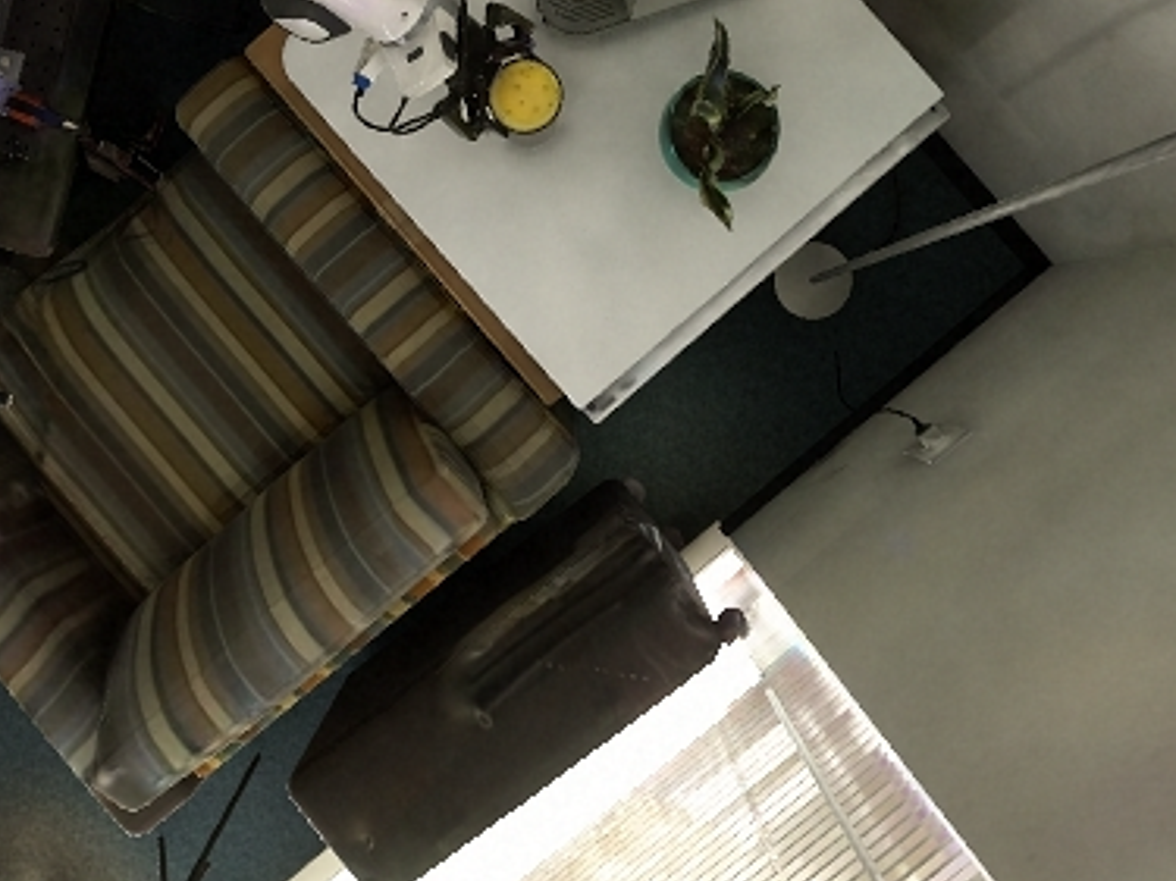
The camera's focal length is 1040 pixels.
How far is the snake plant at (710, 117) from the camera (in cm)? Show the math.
Actual size ≈ 13.7 cm
Endpoints: (671, 96), (776, 153)
Apparent size = √((776 - 671)² + (153 - 96)²) = 119 px
Depth = focal length × actual size / apparent size = 1040 × 13.7 / 119 = 119.7 cm
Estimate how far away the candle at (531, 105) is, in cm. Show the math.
Actual size ≈ 9.9 cm
Endpoints: (503, 66), (552, 134)
Apparent size = √((552 - 503)² + (134 - 66)²) = 84 px
Depth = focal length × actual size / apparent size = 1040 × 9.9 / 84 = 122.6 cm
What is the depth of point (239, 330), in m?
1.581
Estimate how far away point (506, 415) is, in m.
1.370
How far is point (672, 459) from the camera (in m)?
1.996
